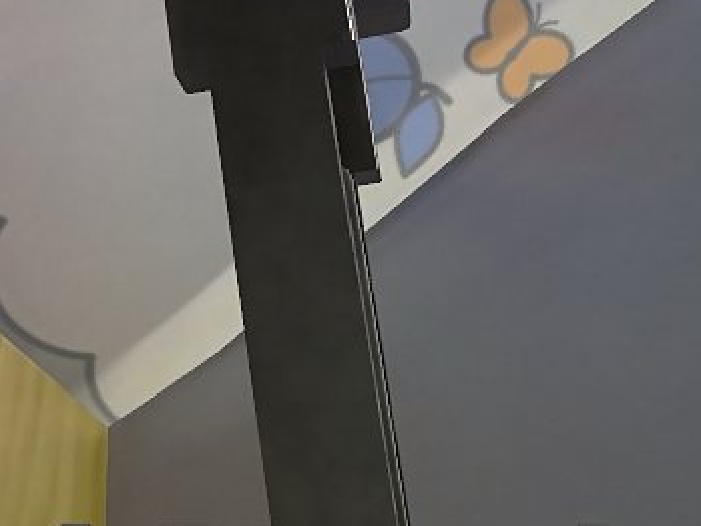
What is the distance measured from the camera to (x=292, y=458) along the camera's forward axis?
0.099 meters

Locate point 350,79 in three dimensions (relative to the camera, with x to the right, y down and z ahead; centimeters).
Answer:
(0.0, -2.7, 14.9)

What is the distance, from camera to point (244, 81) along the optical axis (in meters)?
0.108

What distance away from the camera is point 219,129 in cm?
10.7

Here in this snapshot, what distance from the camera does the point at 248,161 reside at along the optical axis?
0.347ft

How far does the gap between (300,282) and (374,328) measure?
3.6cm

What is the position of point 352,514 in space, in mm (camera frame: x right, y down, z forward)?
(0, 25, 97)

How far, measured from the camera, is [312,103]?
10.6cm

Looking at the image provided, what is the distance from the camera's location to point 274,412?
100 mm

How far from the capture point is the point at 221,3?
0.360 feet

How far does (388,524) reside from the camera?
9.6cm

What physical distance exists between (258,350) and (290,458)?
0.012 meters

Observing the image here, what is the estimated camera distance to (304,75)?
4.22 inches

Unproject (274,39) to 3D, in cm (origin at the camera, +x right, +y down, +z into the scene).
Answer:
(-0.8, -2.4, 10.8)

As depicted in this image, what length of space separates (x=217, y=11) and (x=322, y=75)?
0.045 ft

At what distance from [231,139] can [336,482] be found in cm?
3.8
